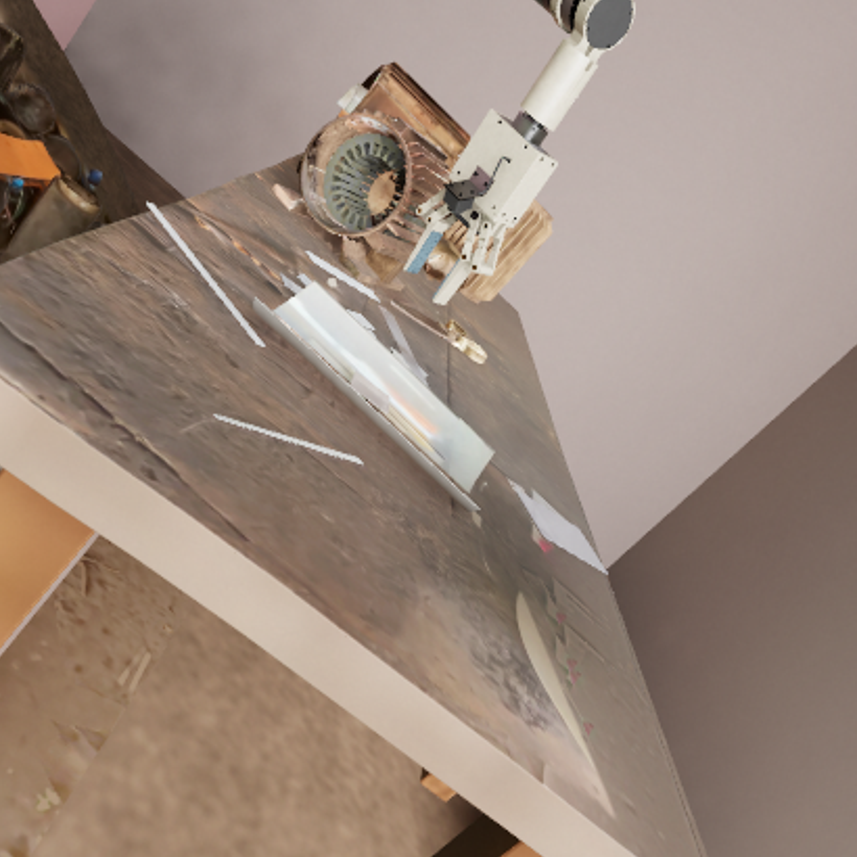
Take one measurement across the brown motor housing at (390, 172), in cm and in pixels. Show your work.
Real size ≈ 15.8 cm
Opposite edges: (338, 236), (422, 134)
Size in the image = √((422 - 338)² + (236 - 134)²) = 132 px
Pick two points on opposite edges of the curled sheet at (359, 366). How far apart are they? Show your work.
Real size ≈ 23.1 cm
Opposite edges: (288, 299), (478, 478)
Size in the image = √((478 - 288)² + (478 - 299)²) = 261 px
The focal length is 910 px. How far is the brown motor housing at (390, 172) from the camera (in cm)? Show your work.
Depth = focal length · real size / size in the image = 910 · 15.8 / 132 = 108.9 cm
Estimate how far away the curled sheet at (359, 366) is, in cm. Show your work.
Depth = focal length · real size / size in the image = 910 · 23.1 / 261 = 80.5 cm
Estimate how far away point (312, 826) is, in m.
1.722
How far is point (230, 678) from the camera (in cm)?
186.0
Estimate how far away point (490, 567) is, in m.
0.701
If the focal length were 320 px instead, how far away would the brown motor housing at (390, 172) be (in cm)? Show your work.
Depth = focal length · real size / size in the image = 320 · 15.8 / 132 = 38.3 cm
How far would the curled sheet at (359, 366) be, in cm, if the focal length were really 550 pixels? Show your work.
Depth = focal length · real size / size in the image = 550 · 23.1 / 261 = 48.7 cm
